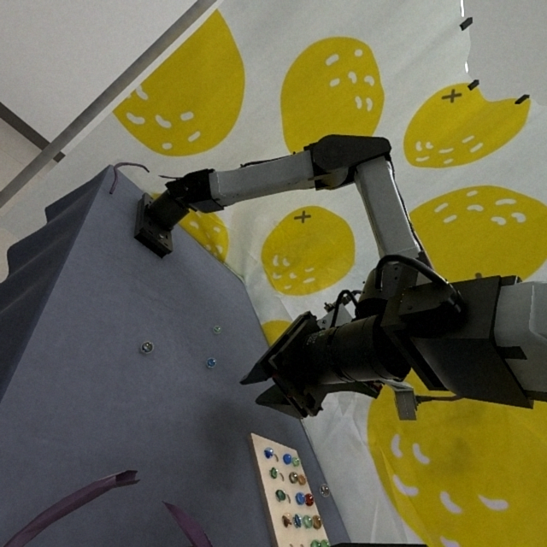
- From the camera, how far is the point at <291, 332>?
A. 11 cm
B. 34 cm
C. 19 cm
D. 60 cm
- B
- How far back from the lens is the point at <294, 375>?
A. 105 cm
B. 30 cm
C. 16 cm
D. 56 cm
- B
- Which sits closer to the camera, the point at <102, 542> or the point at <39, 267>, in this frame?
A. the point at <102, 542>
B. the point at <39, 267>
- A
